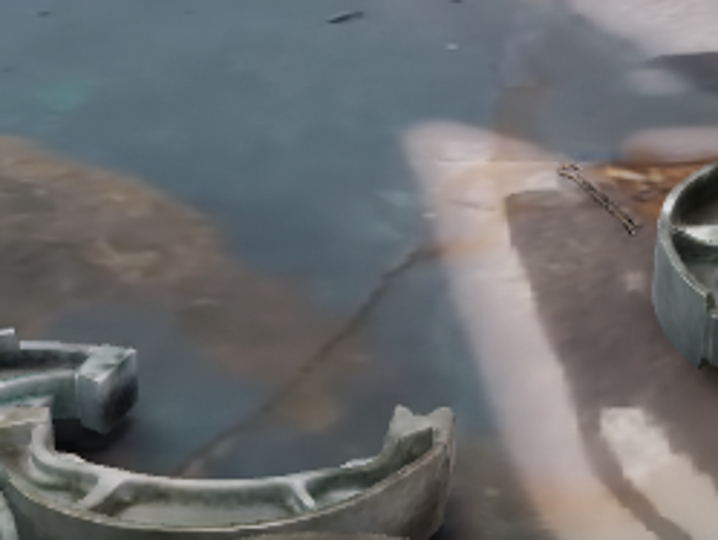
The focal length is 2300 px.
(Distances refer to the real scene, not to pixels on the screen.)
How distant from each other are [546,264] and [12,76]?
0.226m

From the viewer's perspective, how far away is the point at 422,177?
0.753 meters

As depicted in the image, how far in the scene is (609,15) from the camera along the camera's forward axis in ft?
2.834

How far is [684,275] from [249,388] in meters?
0.125

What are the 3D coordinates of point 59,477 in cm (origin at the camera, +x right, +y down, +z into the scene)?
(-7.5, 5.2, 58.0)

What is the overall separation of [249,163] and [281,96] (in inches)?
2.01

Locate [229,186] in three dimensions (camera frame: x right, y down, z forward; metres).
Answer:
(-0.042, -0.027, 0.748)

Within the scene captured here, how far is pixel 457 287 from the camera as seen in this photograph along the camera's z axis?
0.693 meters

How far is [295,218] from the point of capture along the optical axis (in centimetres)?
73.0

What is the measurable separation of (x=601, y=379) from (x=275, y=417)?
92mm

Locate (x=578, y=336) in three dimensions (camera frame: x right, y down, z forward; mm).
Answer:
(63, 19, 669)

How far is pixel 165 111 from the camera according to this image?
2.612ft

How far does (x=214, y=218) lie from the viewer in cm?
73.0

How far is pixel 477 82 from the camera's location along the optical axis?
0.815 meters

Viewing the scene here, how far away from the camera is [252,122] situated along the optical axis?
2.586 feet

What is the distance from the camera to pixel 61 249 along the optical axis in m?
0.713
